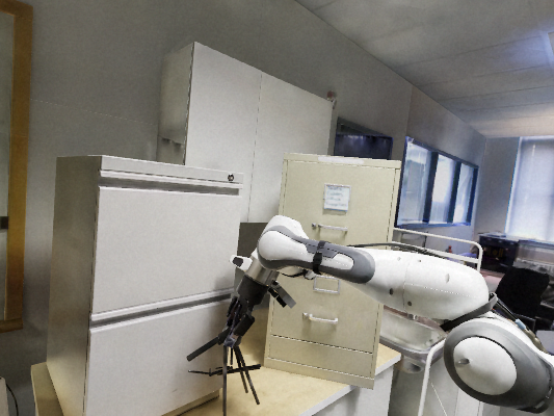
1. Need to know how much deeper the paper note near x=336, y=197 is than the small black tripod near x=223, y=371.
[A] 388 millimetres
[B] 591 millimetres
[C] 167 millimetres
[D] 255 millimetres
[D]
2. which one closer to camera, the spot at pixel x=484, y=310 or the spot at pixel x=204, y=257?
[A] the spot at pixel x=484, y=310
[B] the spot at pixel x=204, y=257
[A]
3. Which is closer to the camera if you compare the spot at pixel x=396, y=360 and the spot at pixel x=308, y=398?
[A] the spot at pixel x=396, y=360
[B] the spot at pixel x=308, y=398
[B]
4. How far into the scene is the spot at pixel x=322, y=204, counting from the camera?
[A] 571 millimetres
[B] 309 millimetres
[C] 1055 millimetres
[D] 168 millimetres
[C]
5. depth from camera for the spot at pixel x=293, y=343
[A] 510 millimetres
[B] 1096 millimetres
[B]
